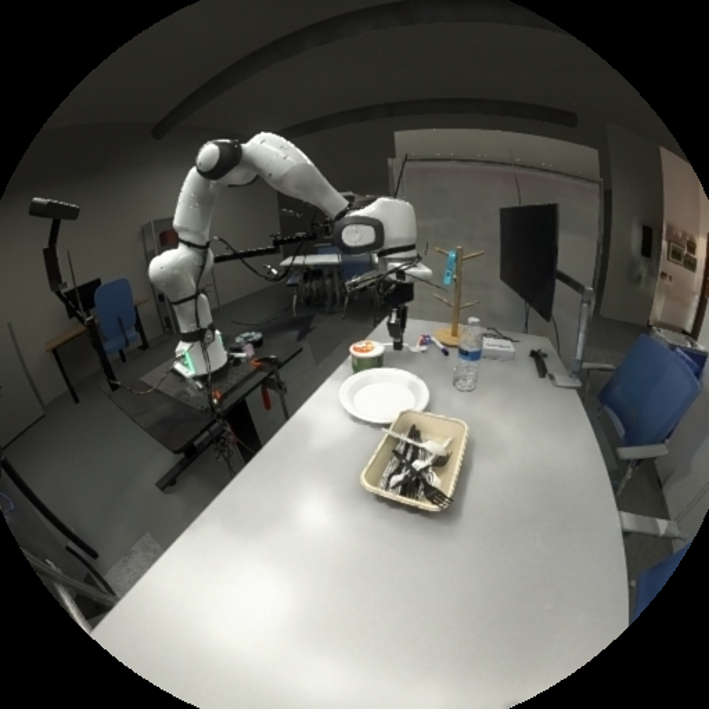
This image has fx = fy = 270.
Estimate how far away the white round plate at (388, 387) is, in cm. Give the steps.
Real size ≈ 21.8 cm
Opposite edges: (339, 396), (428, 396)
Size in pixels = 428 - 339 = 89 px
Depth = focal length × real size / size in pixels = 270 × 21.8 / 89 = 66.1 cm
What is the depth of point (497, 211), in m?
1.237
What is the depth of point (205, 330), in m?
0.715
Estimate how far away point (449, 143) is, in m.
1.148
